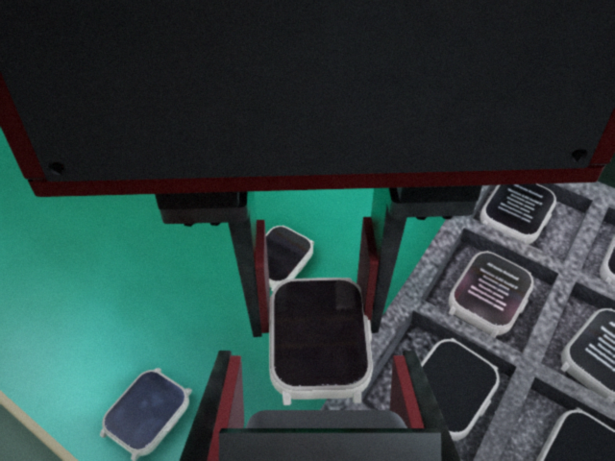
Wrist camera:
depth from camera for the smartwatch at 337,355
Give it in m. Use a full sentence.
The range from the camera to the smartwatch at 337,355 is 0.213 m.

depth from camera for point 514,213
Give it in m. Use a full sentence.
The range from the camera to point 514,213 is 0.369 m.

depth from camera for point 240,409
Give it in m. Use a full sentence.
The range from the camera to point 240,409 is 0.163 m.

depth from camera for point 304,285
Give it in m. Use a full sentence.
The range from the camera to point 304,285 is 0.231 m.

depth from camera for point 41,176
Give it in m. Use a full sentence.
The range from the camera to point 41,176 is 0.156 m.

